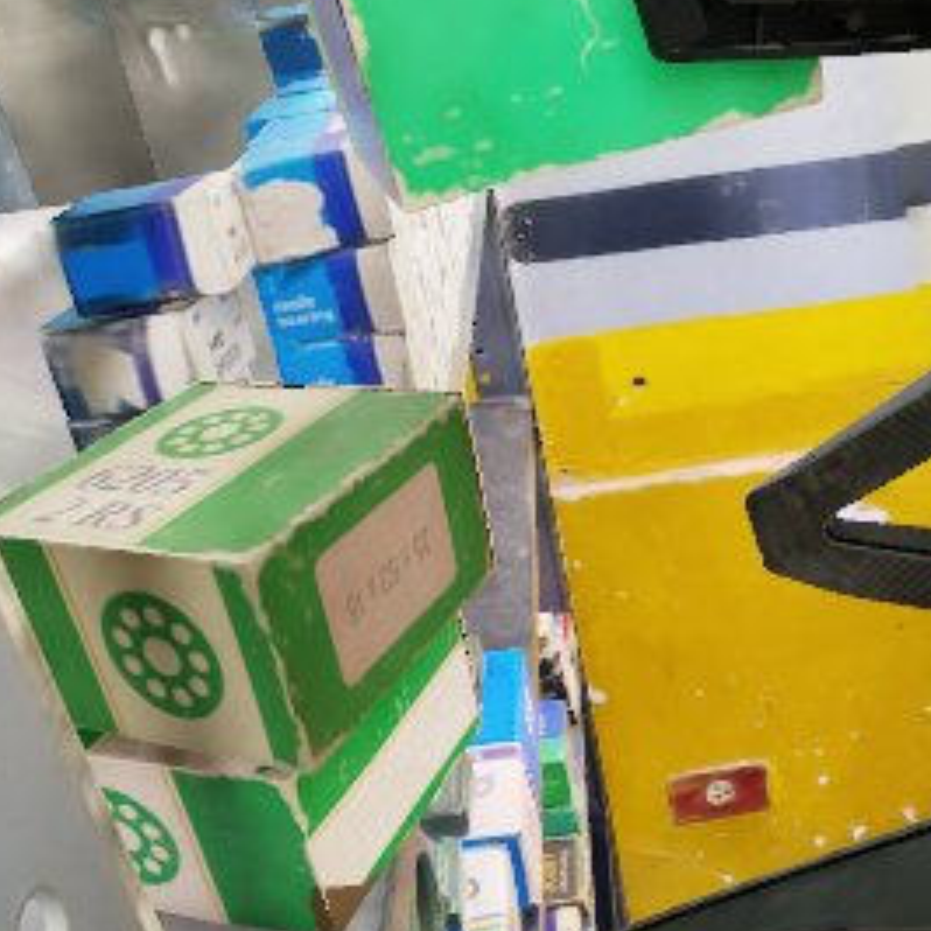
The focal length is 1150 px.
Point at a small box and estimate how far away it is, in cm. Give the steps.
Location: (309, 309)
Edge pixels: (264, 314), (412, 272)
Span in the image = sqrt((412 - 264)**2 + (314 - 272)**2) = 154 px
Real span ~ 4.8 cm
Depth = focal length * real span / span in the image = 1150 * 4.8 / 154 = 35.8 cm
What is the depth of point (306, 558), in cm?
18.1
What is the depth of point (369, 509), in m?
0.195
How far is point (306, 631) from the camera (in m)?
0.183
